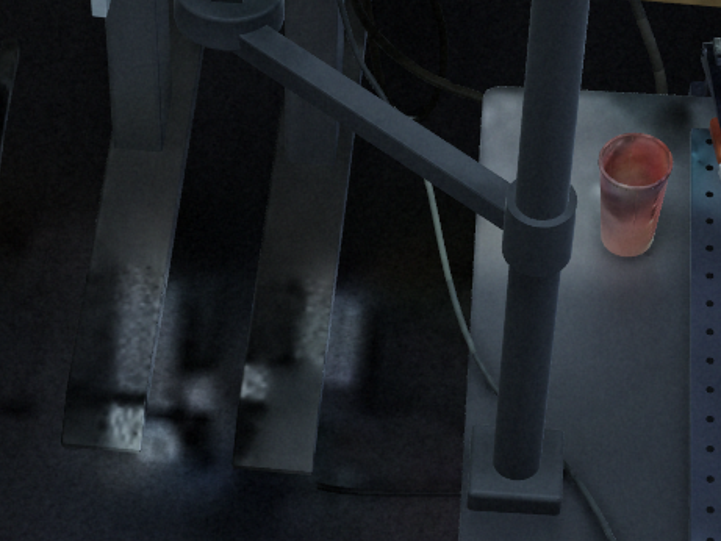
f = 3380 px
- camera range to the dark cable at column 657, row 68: 257 cm
- camera range to the red cup at column 623, row 196: 237 cm
- camera range to pixel column 14, row 230: 336 cm
- camera range to pixel column 2, row 388: 325 cm
